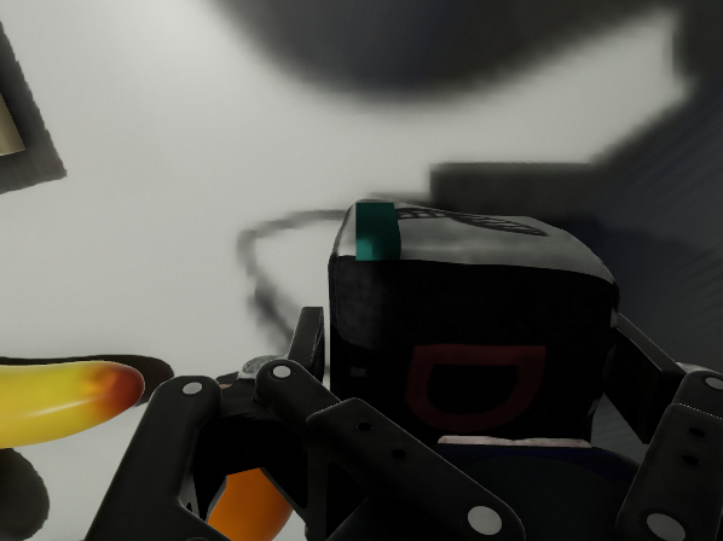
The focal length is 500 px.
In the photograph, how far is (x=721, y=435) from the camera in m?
0.090

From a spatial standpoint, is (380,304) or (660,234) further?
(660,234)

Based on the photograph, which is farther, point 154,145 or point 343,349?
point 154,145

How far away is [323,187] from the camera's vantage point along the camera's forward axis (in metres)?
0.208

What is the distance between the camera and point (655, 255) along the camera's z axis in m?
0.219

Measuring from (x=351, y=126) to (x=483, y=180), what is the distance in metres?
0.059

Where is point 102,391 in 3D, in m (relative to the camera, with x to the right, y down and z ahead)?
(-0.107, 0.050, 0.205)

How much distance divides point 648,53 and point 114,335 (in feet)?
0.833

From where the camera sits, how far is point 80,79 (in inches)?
7.60

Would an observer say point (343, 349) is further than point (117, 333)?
No

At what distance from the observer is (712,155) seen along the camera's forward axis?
205mm

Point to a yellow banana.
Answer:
(69, 399)

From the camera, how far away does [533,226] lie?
0.564ft

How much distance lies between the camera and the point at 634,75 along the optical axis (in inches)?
7.66

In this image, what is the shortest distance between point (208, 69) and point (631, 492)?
0.622 feet

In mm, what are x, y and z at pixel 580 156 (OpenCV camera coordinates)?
(89, -47, 205)

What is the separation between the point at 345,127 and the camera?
7.87 inches

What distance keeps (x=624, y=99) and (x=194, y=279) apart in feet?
0.633
